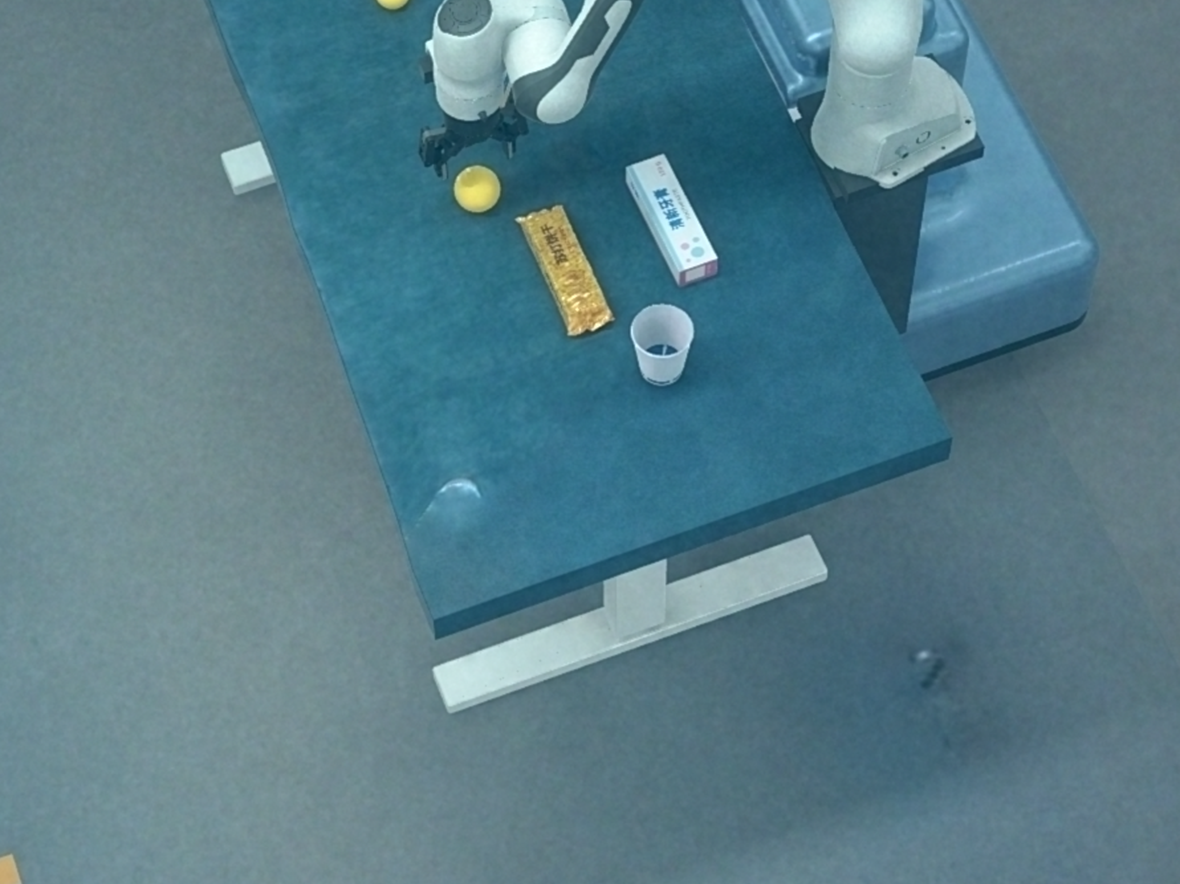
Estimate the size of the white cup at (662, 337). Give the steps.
Actual span ≈ 11.0 cm
Edge pixels: (662, 304), (662, 385)
Apparent span = 385 - 304 = 81 px
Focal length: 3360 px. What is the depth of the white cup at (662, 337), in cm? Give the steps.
Depth = focal length · actual span / apparent span = 3360 · 11.0 / 81 = 456.3 cm
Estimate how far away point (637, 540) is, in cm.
432.8
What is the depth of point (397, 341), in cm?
448.4
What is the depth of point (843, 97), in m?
4.46
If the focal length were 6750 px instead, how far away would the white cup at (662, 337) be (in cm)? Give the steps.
Depth = focal length · actual span / apparent span = 6750 · 11.0 / 81 = 916.7 cm
